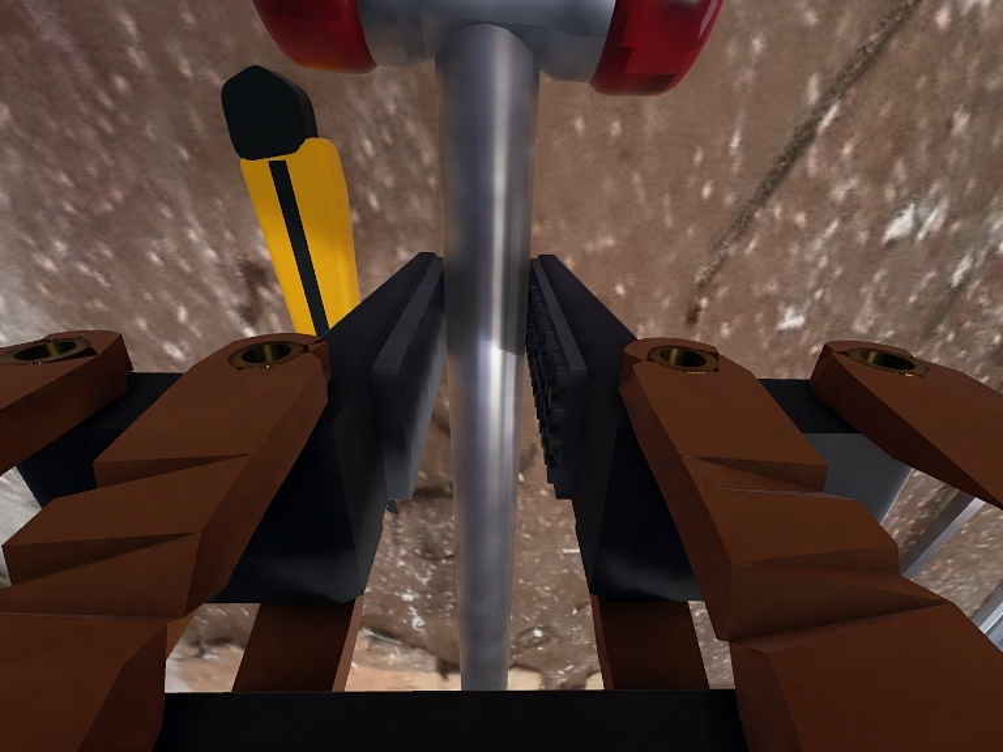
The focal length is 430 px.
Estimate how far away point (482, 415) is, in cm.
10.2
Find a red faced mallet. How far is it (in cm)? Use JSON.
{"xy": [485, 430], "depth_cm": 10.4}
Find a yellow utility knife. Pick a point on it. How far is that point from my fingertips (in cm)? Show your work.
Where the fingertips would meet: at (486, 298), depth ≈ 10.8 cm
Yellow utility knife: at (316, 206), depth ≈ 12.2 cm
Ahead = object depth − fingertip depth = 12.2 − 10.8 = 1.4 cm
Right of the fingertips ≈ -4.9 cm
Down from the fingertips ≈ -2.9 cm
Straight-line distance = √(ahead² + right² + down²) = √(1.4² + (-4.9)² + (-2.9)²) = 5.9 cm
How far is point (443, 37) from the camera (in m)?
0.07
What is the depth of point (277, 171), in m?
0.12
